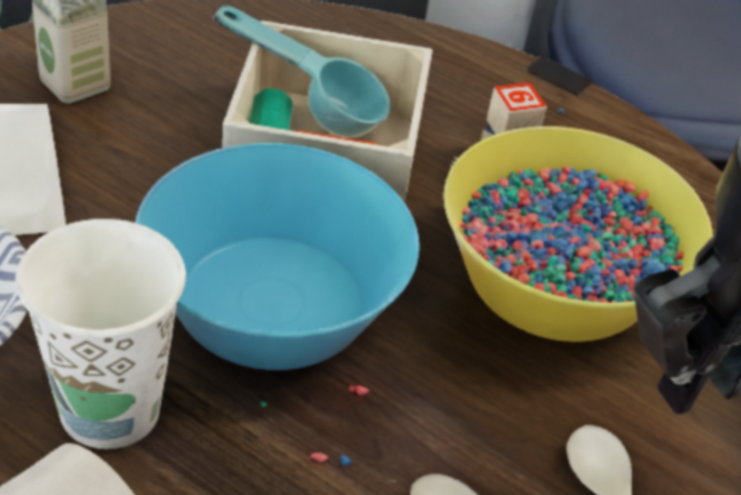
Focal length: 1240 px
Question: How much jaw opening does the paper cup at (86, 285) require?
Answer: Roughly 7.7 cm

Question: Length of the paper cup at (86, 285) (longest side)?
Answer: Roughly 12.8 cm

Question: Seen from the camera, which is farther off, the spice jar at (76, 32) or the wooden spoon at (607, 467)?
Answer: The spice jar

